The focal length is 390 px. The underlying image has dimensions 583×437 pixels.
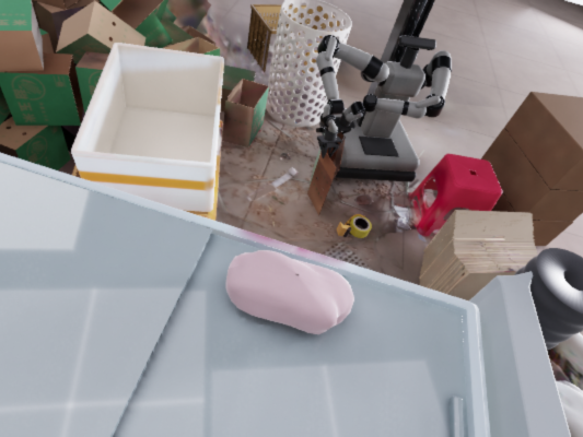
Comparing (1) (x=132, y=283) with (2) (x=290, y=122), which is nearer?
(1) (x=132, y=283)

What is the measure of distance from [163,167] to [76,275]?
505mm

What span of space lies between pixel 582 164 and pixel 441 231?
63.3cm

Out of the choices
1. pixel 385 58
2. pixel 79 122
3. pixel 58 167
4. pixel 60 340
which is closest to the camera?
pixel 60 340

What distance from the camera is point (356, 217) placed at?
6.623 ft

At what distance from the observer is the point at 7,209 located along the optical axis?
2.820ft

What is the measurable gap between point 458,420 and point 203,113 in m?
1.503

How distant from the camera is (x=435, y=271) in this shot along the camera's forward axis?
175.2 centimetres

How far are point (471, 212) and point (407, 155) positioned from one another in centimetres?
52.7

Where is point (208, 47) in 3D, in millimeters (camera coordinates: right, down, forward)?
(-453, -931, 2136)

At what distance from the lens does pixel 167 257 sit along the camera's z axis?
0.862 m

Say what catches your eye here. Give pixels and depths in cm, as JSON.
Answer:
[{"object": "white foam box", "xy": [120, 149], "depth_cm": 153.3}, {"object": "pink bag", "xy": [264, 285], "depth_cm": 76.5}, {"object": "white perforated basket", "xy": [293, 107], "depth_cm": 262.4}, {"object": "large blue-grey container", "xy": [477, 382], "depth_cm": 81.6}, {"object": "low red plastic stool", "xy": [459, 181], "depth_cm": 189.4}, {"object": "green cardboard box", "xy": [235, 120], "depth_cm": 216.5}]

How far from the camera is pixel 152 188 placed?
1.291 m

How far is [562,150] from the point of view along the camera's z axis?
1783 millimetres

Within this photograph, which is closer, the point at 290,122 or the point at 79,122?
the point at 79,122

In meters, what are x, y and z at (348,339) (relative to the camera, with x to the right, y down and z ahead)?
(0.120, 0.256, 0.841)

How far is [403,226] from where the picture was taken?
2093 mm

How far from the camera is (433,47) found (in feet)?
6.023
